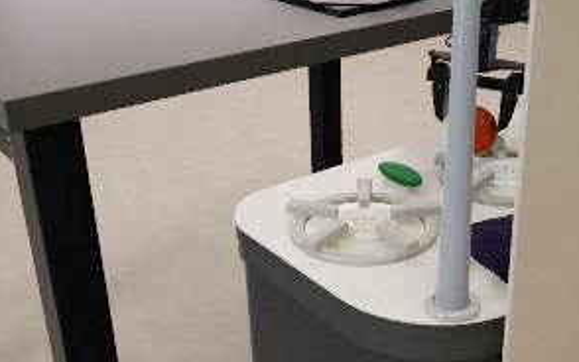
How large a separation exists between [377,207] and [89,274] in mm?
278

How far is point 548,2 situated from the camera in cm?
53.2

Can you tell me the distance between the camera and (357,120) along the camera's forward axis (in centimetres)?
269.7

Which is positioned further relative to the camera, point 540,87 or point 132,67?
point 132,67

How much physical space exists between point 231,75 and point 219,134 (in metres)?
1.807

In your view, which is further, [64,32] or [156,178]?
[156,178]

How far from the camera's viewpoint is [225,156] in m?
2.478

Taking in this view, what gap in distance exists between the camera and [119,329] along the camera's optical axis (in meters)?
1.709

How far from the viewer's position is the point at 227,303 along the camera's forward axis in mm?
1772

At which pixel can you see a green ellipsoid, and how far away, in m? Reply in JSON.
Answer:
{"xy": [392, 174], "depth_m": 0.827}

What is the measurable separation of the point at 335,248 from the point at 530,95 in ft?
0.771

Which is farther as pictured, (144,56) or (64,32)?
(64,32)

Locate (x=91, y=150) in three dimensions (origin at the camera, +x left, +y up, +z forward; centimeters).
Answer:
(56.2, 8.6, 255.6)

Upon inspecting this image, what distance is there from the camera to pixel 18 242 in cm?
205.6

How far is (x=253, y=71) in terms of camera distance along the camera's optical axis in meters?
0.845

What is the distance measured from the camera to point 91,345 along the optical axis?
2.827 ft

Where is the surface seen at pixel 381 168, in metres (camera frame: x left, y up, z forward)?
(-0.089, 0.013, 0.843)

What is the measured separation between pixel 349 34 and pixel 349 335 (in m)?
0.354
